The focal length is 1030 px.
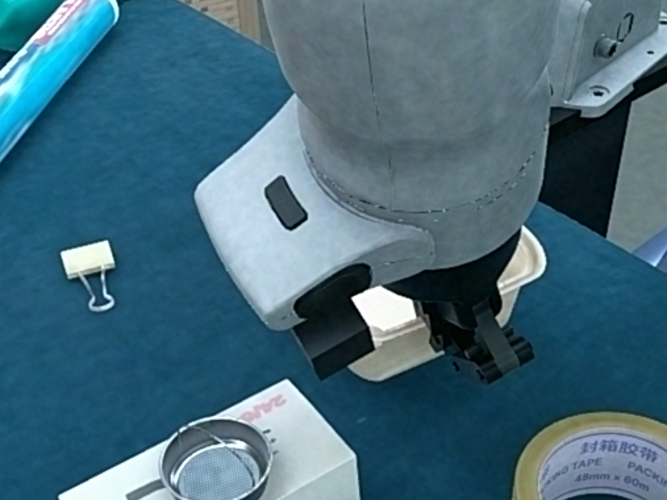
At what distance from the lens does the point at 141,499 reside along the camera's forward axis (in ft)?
1.513

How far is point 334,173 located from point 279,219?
36mm

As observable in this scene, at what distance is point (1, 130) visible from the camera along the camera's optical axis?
76.3cm

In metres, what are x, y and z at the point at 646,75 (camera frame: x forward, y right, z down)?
(0.818, 0.245, -0.136)

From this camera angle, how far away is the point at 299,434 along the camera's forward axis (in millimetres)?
487

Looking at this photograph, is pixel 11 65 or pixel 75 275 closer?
pixel 75 275

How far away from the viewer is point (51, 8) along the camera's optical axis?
912 millimetres

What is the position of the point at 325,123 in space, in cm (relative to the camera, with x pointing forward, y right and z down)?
(31.7, -0.2, -3.8)

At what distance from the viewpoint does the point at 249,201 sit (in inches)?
14.89

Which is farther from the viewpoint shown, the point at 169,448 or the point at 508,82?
the point at 169,448

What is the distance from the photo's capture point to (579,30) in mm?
754

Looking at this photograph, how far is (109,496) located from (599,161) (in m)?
0.550

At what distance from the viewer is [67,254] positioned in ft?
2.219

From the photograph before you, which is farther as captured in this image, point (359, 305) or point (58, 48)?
point (58, 48)

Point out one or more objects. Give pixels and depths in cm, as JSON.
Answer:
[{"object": "blue cylinder", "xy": [33, 90], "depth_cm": 80.4}]

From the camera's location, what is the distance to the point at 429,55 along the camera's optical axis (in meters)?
0.272

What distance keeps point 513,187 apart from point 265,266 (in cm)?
9.1

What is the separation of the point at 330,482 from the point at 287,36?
0.252 m
